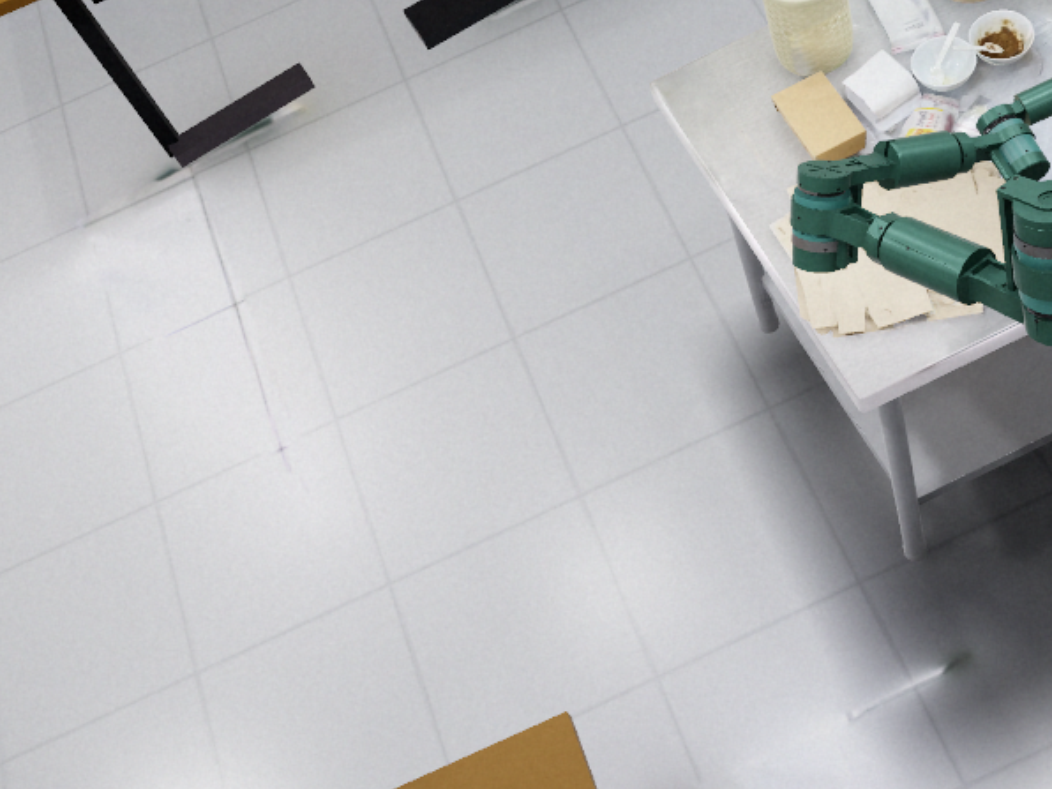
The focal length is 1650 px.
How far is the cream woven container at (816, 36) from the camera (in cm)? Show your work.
Real size ≈ 13.0 cm
Edges: (771, 40), (852, 20)
Size in the image = √((852 - 771)² + (40 - 20)²) = 83 px
Depth = focal length × real size / size in the image = 1650 × 13.0 / 83 = 258.4 cm
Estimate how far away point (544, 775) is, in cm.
242.2
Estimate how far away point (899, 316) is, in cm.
236.7
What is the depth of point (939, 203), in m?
2.46
